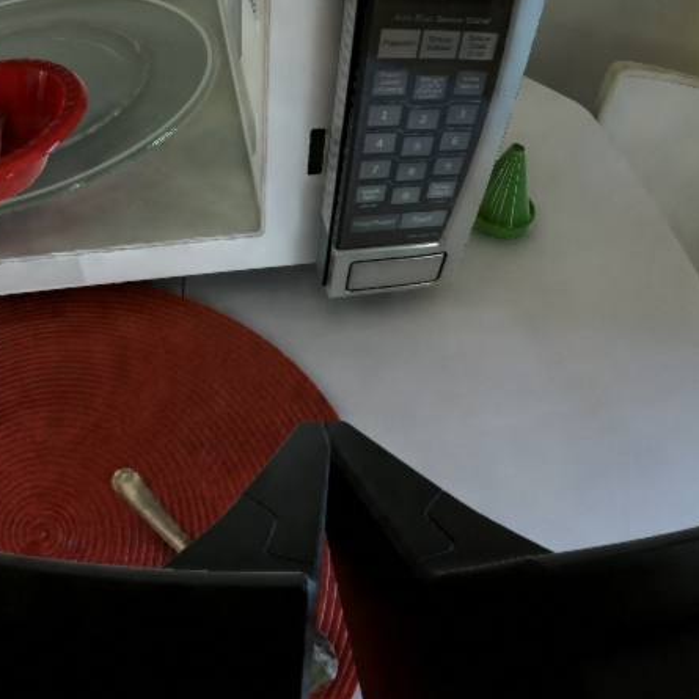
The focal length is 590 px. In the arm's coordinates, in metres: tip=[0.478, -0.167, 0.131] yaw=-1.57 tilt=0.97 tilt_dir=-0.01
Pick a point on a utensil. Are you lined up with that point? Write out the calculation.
Utensil: pixel (151, 508)
Where the gripper would land if it went straight down: (277, 616)
Offset right in the image ≈ -0.069 m
Offset up in the image ≈ 0.058 m
Image right, in the arm's axes = (cos(yaw), sin(yaw)) = (cos(-1.57), sin(-1.57)) = (0.001, -1.000)
Image up, in the arm's axes = (-sin(yaw), cos(yaw)) = (1.000, 0.001)
Move = offset right * image right + offset up * image up = -0.069 * (0.001, -1.000) + 0.058 * (1.000, 0.001) = (0.058, 0.069) m
Goal = tip + move = (0.478, -0.167) + (0.058, 0.069) = (0.536, -0.098) m
Distance to move = sqrt(0.058^2 + 0.069^2) = 0.090 m
Lined up (within 0.02 m)? 0.090 >= 0.02, so no
